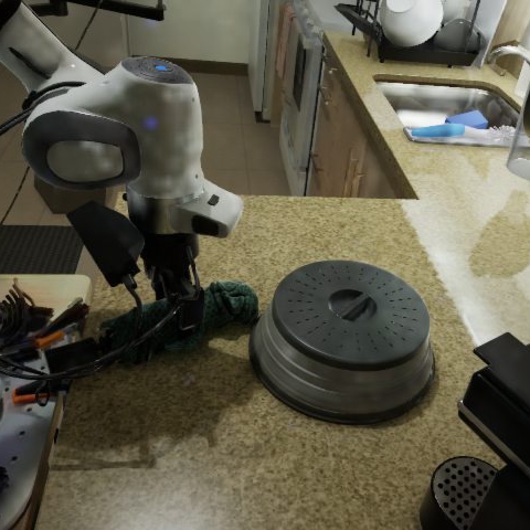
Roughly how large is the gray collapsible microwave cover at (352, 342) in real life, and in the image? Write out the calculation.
Physical span ≈ 24.4 cm
Endpoints: (248, 342), (430, 342)
Apparent span = 430 - 248 = 182 px
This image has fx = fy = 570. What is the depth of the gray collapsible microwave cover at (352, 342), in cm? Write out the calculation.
Distance from the camera = focal length * physical span / apparent span = 570 * 24.4 / 182 = 76.4 cm
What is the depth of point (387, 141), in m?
1.426
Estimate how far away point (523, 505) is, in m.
0.448
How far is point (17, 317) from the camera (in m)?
0.901
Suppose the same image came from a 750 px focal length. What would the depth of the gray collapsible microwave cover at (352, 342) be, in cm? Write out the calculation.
Distance from the camera = focal length * physical span / apparent span = 750 * 24.4 / 182 = 100.5 cm
